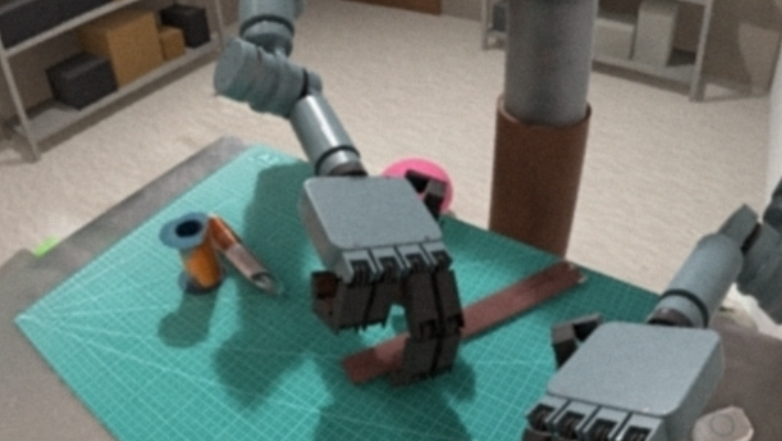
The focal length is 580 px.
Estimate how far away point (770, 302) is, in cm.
40.9
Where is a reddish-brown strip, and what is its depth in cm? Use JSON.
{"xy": [502, 304], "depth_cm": 56.6}
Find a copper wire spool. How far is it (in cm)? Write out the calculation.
Location: (192, 228)
Opposite edges: (179, 218), (210, 292)
Size in the image = √((210 − 179)² + (292 − 218)²) = 80 px
True size ≈ 9.0 cm
Distance from the camera = focal length × true size ÷ size in the image = 580 × 9.0 ÷ 80 = 65.2 cm
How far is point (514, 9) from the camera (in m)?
0.794
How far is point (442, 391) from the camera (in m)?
0.496
